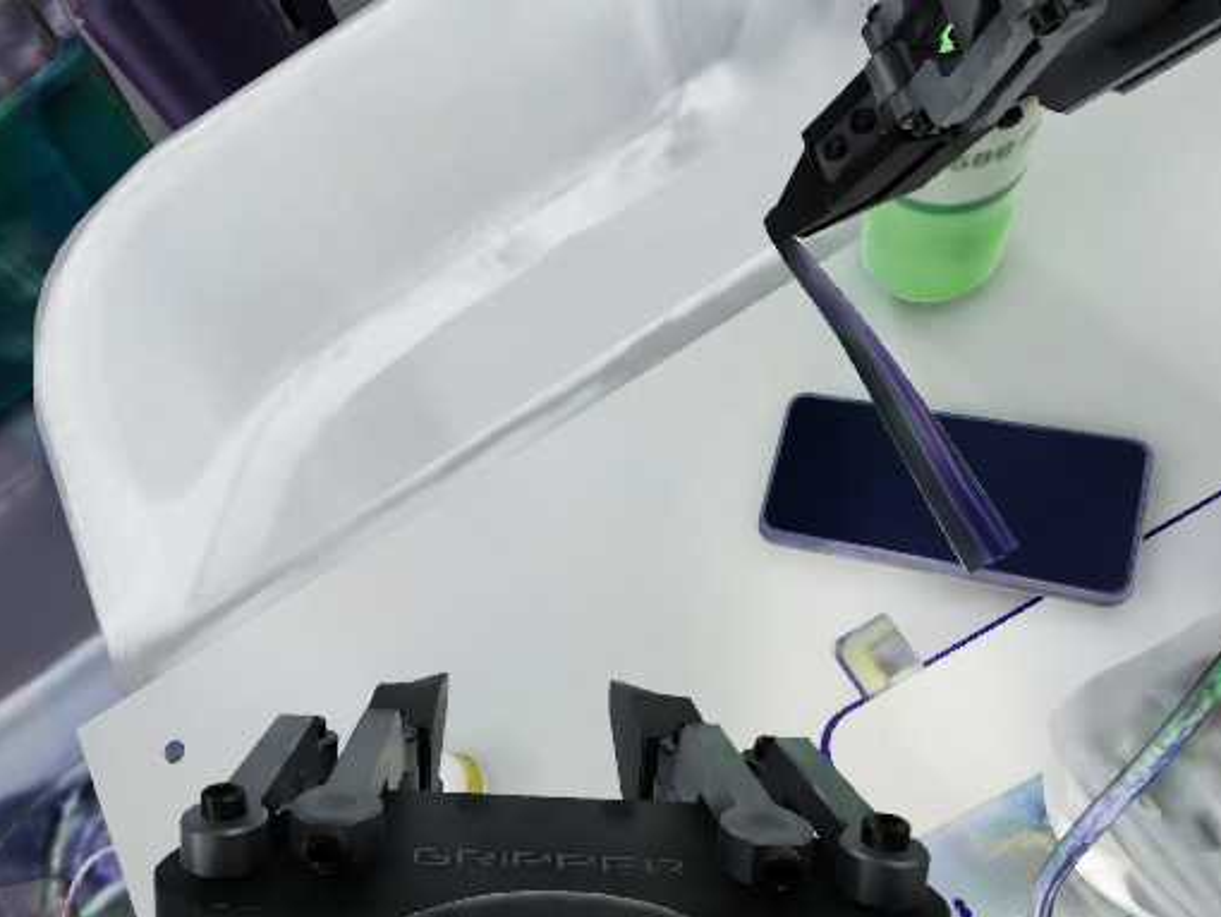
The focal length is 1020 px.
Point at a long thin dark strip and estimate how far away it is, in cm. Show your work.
Location: (982, 535)
Edge pixels: (820, 265), (993, 560)
Apparent size = √((993 − 820)² + (560 − 265)²) = 342 px
True size ≈ 9.1 cm
Depth = focal length × true size ÷ apparent size = 1020 × 9.1 ÷ 342 = 27.1 cm
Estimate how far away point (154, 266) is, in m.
0.75
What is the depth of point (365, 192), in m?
0.80
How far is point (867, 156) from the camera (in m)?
0.23
